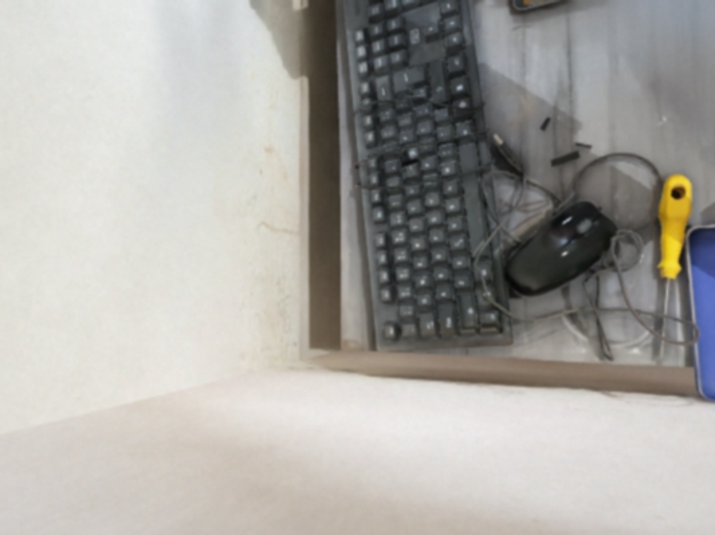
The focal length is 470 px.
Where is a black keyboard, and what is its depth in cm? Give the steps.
Position in the image: (439, 110)
Edge pixels: (361, 180), (490, 165)
Apparent size = sqrt((490 - 361)^2 + (180 - 165)^2) = 130 px
Physical size: about 12.9 cm
Distance from the camera = focal length * physical size / apparent size = 470 * 12.9 / 130 = 46.6 cm
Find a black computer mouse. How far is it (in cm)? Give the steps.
Position in the image: (541, 264)
Edge pixels: (540, 229), (580, 275)
Apparent size = sqrt((580 - 540)^2 + (275 - 229)^2) = 61 px
Physical size: about 5.1 cm
Distance from the camera = focal length * physical size / apparent size = 470 * 5.1 / 61 = 39.3 cm
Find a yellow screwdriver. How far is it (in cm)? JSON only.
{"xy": [672, 209], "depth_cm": 40.0}
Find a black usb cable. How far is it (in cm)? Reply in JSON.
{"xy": [635, 236], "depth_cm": 40.5}
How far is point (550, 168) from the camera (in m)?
0.453
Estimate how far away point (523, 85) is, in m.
0.469
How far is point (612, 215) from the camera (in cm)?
43.0
